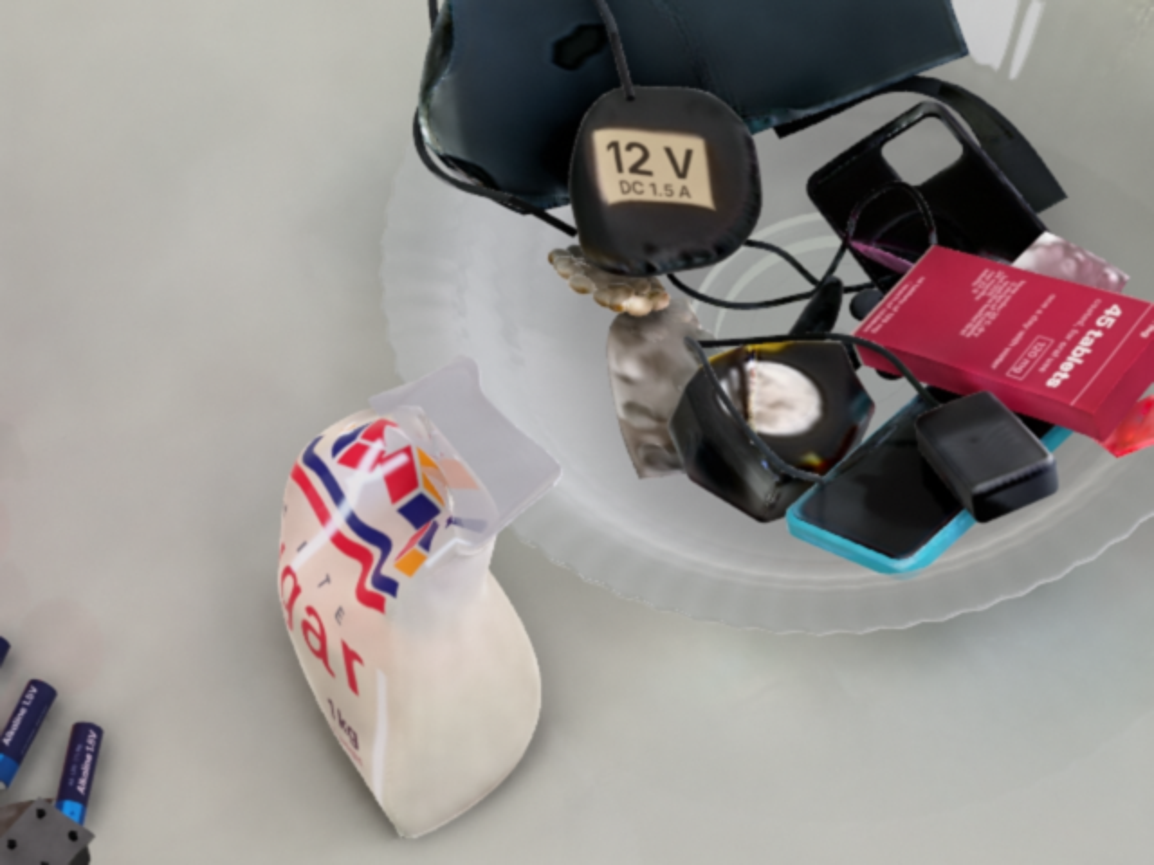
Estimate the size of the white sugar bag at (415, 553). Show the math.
Actual size ≈ 19.0 cm
Opposite edges: (391, 821), (433, 371)
Apparent size = √((433 - 391)² + (821 - 371)²) = 452 px
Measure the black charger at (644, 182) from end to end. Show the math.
Actual size ≈ 8.6 cm
Opposite edges: (569, 182), (760, 182)
Apparent size = 760 - 569 = 191 px
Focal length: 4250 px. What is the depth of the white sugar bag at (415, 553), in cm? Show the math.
Distance = focal length · actual size / apparent size = 4250 · 19.0 / 452 = 178.7 cm
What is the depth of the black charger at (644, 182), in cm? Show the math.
Distance = focal length · actual size / apparent size = 4250 · 8.6 / 191 = 191.4 cm
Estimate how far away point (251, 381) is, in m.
1.919
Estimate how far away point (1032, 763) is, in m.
1.777
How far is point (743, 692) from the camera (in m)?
1.809
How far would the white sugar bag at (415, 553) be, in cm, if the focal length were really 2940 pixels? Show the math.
Distance = focal length · actual size / apparent size = 2940 · 19.0 / 452 = 123.6 cm
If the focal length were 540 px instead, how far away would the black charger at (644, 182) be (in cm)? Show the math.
Distance = focal length · actual size / apparent size = 540 · 8.6 / 191 = 24.3 cm
